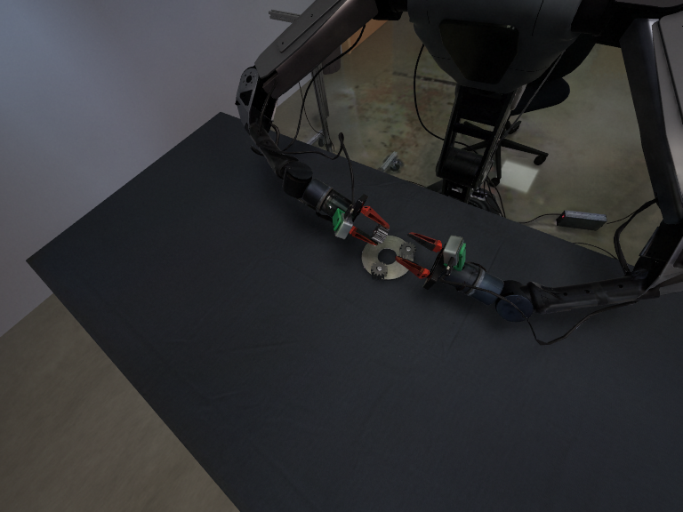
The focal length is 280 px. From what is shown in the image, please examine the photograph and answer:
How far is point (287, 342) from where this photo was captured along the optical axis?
674 mm

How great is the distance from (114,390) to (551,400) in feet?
6.64

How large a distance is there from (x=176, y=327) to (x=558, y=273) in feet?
3.17

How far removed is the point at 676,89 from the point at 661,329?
47.5 centimetres

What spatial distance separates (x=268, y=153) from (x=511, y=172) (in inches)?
77.60

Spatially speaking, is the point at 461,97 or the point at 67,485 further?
the point at 67,485

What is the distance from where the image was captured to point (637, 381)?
0.55m

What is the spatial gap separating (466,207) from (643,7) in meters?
0.47

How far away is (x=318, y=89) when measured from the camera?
1631 millimetres

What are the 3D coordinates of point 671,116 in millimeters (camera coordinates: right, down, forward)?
(476, -202, 405)

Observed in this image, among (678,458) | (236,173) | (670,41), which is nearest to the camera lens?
(670,41)

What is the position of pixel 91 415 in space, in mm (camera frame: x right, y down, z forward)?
(-1354, 863, 1518)

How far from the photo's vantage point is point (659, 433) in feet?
1.65

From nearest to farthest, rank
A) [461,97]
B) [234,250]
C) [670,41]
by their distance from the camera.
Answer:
[670,41] < [234,250] < [461,97]

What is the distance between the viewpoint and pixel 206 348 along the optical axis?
2.270 ft

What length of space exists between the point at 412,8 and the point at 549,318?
2.344 feet

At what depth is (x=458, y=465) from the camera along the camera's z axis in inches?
20.30

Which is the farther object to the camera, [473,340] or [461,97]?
[461,97]

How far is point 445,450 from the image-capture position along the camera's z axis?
52.9 centimetres

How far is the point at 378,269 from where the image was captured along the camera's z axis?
27.79 inches

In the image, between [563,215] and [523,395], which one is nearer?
[523,395]

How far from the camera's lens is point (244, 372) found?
2.135 ft

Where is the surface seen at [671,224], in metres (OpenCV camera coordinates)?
(0.520, -0.050, 0.442)
